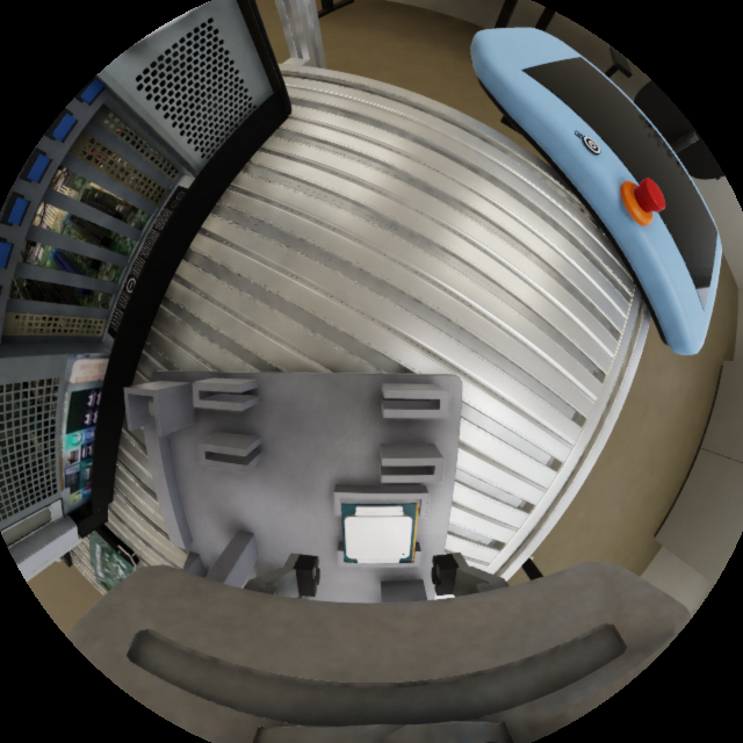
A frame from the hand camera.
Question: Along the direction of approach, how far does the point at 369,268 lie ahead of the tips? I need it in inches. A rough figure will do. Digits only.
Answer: 1

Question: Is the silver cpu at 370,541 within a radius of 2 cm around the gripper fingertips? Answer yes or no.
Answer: no

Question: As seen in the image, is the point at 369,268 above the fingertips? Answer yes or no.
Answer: yes

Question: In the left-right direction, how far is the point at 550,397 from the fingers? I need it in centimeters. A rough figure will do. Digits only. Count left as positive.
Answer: -13

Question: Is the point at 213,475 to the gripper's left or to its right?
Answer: left

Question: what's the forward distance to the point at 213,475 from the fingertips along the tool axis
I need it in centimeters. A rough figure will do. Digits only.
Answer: 4

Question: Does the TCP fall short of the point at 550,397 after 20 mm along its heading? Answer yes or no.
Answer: yes

